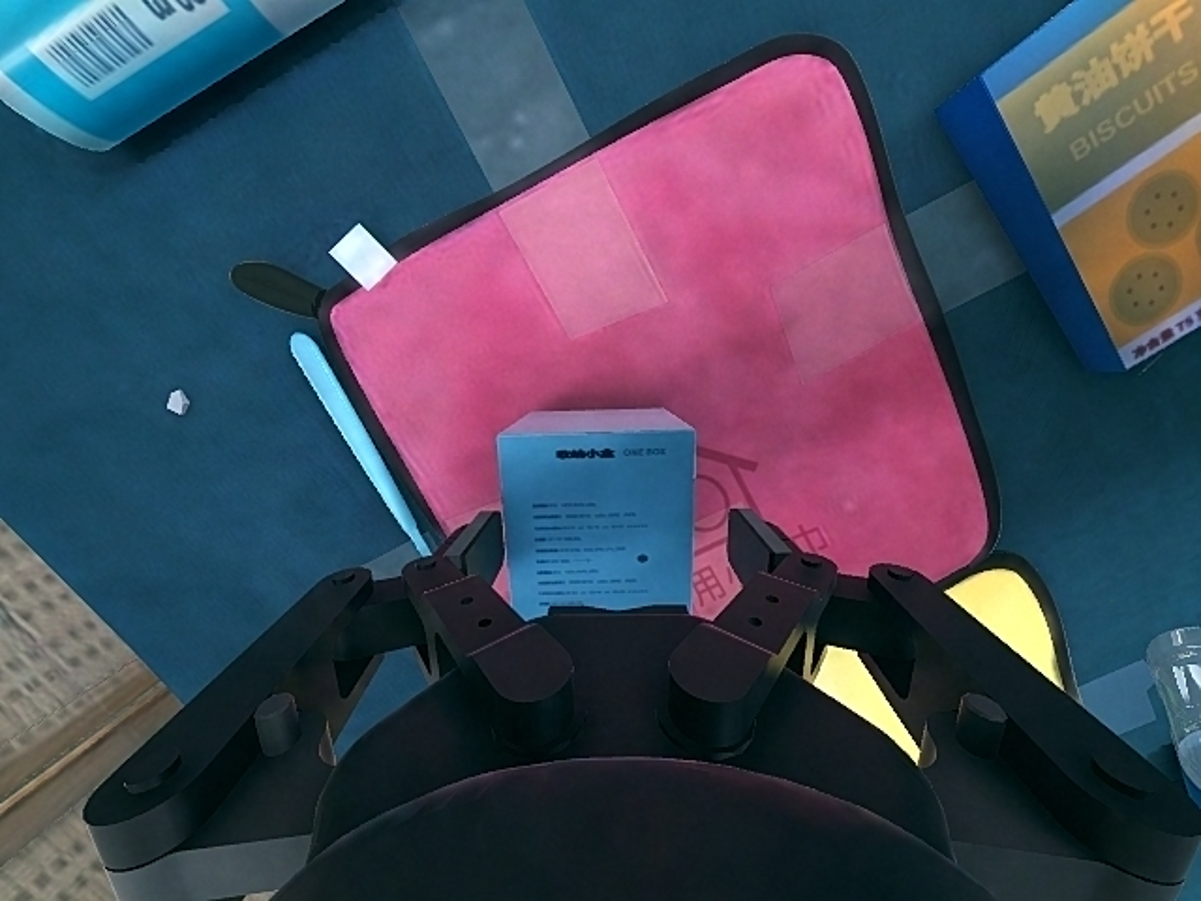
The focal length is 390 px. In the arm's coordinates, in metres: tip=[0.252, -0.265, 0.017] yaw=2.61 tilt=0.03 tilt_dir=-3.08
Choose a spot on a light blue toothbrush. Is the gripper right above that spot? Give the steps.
Light blue toothbrush: at (357, 442)
Going straight down, the gripper lands at: (610, 481)
Gap right in the image ≈ -0.134 m
Gap up in the image ≈ 0.025 m
Image right, in the arm's axes = (cos(yaw), sin(yaw)) = (cos(2.61), sin(2.61)) = (-0.862, 0.507)
Image up, in the arm's axes = (-sin(yaw), cos(yaw)) = (-0.507, -0.862)
Move = gap right * image right + gap up * image up = -0.134 * (-0.862, 0.507) + 0.025 * (-0.507, -0.862) = (0.103, -0.089) m
Target = tip + move = (0.252, -0.265) + (0.103, -0.089) = (0.355, -0.354) m
Length of the move = sqrt(0.103^2 + (-0.089)^2) = 0.136 m
Lined up (within 0.02 m)? 0.136 >= 0.02, so no
